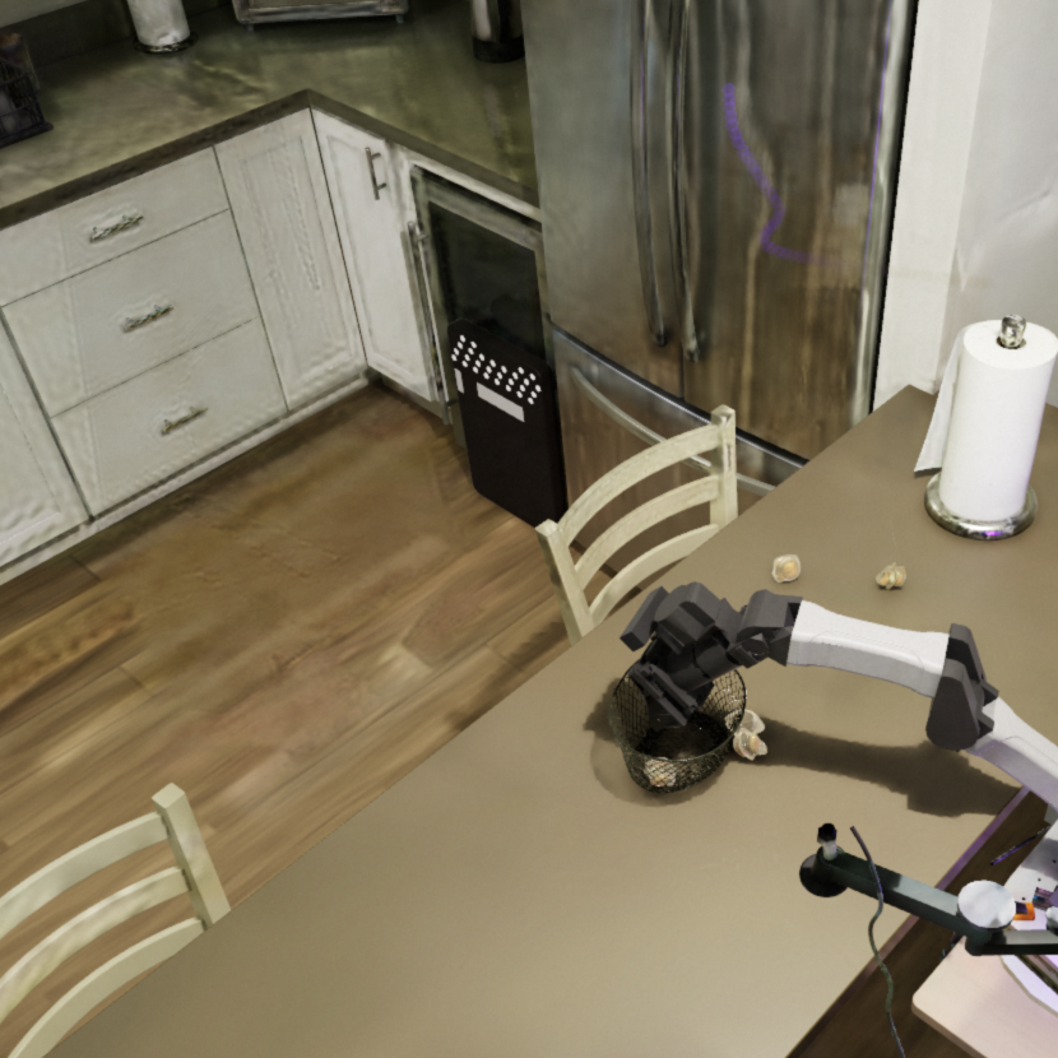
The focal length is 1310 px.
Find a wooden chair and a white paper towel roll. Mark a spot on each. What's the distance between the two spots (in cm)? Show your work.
Wooden chair: at (198, 864), depth ≈ 173.7 cm
White paper towel roll: at (994, 450), depth ≈ 197.0 cm
Gap across the image ≈ 125.4 cm
Depth gap = 197.0 − 173.7 = 23.3 cm
Distance = √(gap across the image² + depth gap²) = √(125.4² + 23.3²) = 127.5 cm
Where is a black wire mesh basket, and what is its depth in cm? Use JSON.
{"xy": [714, 761], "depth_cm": 176.7}
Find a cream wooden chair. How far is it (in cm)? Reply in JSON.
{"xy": [607, 544], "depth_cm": 221.8}
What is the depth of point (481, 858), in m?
1.67
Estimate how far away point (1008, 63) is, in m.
1.98
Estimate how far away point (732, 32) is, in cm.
211.3
